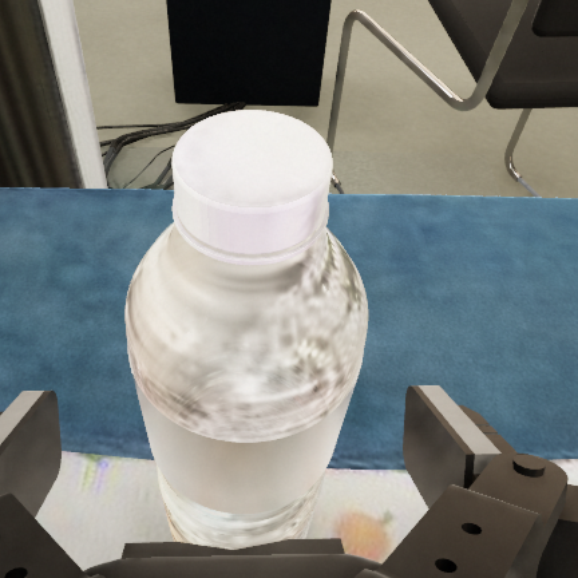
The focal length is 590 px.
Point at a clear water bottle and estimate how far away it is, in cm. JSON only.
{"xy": [258, 363], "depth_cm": 11.9}
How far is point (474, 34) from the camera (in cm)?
106.8
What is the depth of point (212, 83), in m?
1.70
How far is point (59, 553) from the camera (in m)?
0.07
